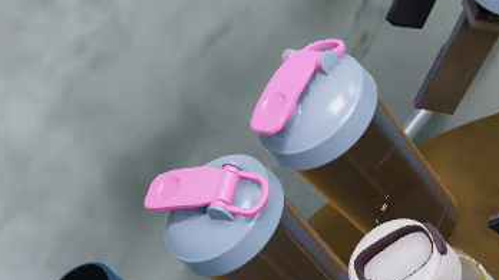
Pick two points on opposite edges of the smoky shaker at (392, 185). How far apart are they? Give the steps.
Real size ≈ 7.4 cm
Edge pixels: (352, 222), (424, 158)
Size in the image = √((424 − 352)² + (222 − 158)²) = 96 px
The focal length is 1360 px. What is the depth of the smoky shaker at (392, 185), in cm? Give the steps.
Distance = focal length × real size ÷ size in the image = 1360 × 7.4 ÷ 96 = 104.8 cm
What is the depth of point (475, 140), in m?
1.122
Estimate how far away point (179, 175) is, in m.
0.981
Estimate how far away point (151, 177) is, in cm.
137.4
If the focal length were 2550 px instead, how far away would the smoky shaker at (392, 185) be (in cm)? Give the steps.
Distance = focal length × real size ÷ size in the image = 2550 × 7.4 ÷ 96 = 196.6 cm
